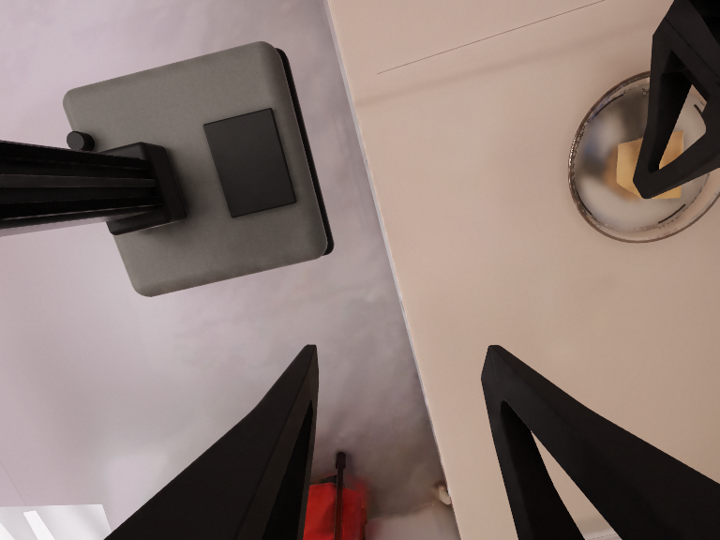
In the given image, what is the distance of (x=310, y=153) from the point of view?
87.7 centimetres

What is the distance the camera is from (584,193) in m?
0.232

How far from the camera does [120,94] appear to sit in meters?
0.746

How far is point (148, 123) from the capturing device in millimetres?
760

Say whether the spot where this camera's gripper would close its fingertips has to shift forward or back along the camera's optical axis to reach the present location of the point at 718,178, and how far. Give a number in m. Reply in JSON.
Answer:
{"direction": "forward", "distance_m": 0.116}

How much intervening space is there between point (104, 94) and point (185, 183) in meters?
0.229

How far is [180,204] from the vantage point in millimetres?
776

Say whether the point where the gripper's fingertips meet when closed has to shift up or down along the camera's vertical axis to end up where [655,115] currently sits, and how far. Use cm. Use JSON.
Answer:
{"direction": "up", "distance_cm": 10.0}

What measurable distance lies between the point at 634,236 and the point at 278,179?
674 mm

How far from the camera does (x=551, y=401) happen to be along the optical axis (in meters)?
0.072

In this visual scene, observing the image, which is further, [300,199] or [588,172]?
[300,199]

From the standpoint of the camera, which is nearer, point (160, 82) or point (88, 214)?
point (88, 214)

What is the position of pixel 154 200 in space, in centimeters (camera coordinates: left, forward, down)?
(38.4, 68.1, -13.0)

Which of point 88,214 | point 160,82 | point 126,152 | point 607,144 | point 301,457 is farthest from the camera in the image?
point 160,82

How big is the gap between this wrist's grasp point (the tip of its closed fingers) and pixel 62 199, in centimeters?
57.5

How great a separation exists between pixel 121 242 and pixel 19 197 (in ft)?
1.350

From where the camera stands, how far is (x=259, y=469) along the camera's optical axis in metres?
0.054

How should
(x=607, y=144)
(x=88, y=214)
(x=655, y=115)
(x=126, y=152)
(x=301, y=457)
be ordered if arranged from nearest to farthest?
(x=301, y=457)
(x=655, y=115)
(x=607, y=144)
(x=88, y=214)
(x=126, y=152)

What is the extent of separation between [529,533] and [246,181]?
79.5 centimetres

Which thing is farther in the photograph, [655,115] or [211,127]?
[211,127]

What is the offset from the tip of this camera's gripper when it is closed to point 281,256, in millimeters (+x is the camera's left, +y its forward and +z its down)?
(189, 720, -57)

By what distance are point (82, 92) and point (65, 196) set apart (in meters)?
0.405

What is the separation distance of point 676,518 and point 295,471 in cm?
7.0

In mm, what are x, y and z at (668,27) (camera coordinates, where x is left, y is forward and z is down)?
(-126, 149, -99)

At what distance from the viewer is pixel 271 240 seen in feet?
2.681

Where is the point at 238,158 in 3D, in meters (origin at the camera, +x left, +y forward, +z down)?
(0.257, 0.771, -0.235)

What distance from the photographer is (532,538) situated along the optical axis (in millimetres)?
79
